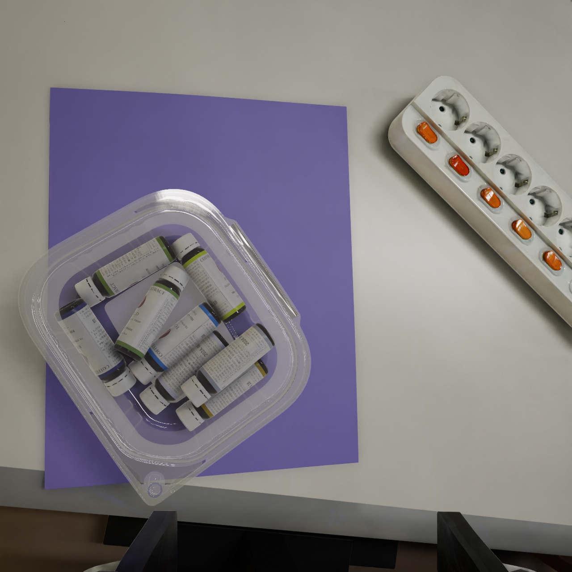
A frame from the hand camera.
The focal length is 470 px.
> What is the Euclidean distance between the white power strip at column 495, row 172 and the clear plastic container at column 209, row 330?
Close to 0.315 m.
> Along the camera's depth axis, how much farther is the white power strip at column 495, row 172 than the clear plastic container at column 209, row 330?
Around 0.115 m, I think.
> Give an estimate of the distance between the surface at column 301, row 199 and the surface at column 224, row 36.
They're about 0.166 m apart.
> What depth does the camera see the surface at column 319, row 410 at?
Around 0.415 m.
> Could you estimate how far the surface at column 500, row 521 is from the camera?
It's about 0.445 m away.
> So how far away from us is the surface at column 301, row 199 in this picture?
The depth is 0.429 m.
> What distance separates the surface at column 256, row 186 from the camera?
Depth: 0.422 m.
